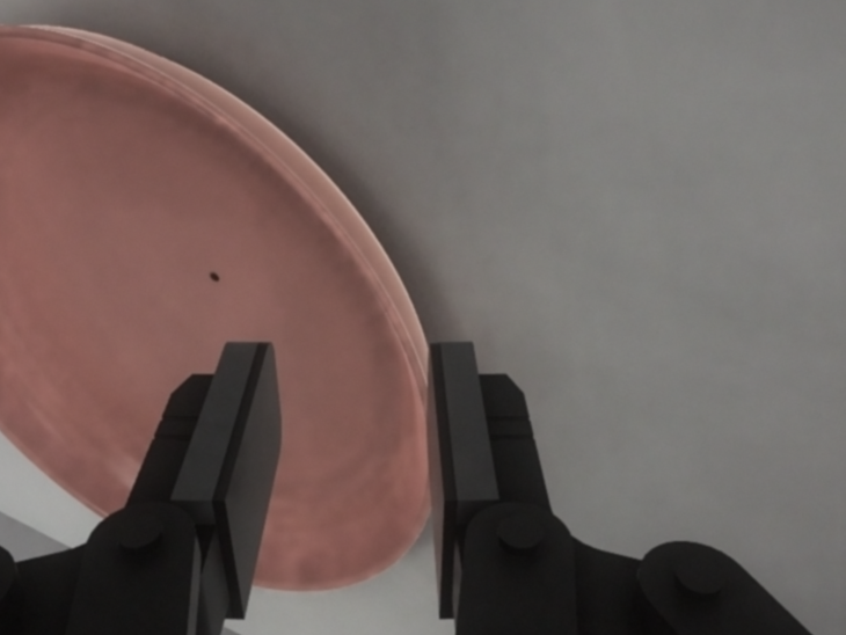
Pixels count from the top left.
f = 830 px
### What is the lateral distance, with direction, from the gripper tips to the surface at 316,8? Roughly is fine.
Left by 1 centimetre

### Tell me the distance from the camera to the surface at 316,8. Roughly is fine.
19 centimetres

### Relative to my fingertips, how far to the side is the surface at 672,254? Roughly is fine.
Right by 7 centimetres

